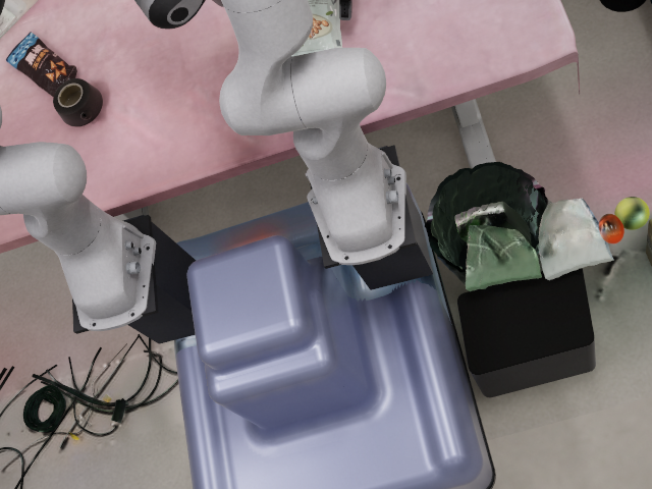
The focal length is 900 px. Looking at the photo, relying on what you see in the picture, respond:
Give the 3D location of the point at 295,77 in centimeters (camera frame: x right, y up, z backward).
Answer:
(-4.4, 24.3, -131.3)

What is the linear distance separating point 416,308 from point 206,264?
1.593 ft

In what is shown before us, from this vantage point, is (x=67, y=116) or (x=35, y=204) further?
(x=67, y=116)

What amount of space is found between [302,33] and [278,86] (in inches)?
3.82

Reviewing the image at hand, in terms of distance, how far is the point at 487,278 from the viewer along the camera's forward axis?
1.954 m

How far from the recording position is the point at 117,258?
5.416 feet

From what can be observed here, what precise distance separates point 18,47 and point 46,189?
2.487 ft

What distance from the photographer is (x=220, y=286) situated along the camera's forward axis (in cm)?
163.3

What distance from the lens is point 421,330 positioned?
1.878 metres

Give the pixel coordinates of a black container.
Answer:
(71, 103)

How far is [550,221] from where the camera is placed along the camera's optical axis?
1.942m

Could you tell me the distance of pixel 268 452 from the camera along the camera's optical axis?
1894mm

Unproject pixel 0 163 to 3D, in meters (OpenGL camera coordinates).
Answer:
(-0.507, 0.126, -1.411)

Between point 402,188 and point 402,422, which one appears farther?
point 402,422

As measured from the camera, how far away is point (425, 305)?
1.907 meters

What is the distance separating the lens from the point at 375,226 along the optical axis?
1.551 meters

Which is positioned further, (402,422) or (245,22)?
(402,422)
